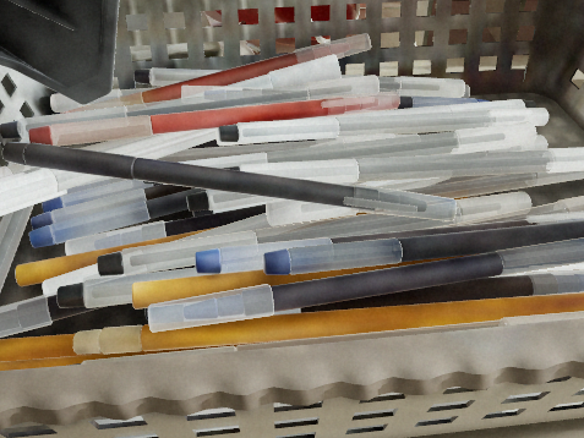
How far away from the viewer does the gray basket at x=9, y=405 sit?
7.4 cm
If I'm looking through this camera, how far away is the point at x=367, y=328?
15.3 cm
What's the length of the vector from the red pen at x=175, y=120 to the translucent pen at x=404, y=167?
8.3 cm
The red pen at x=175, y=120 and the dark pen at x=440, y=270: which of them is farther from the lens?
the red pen
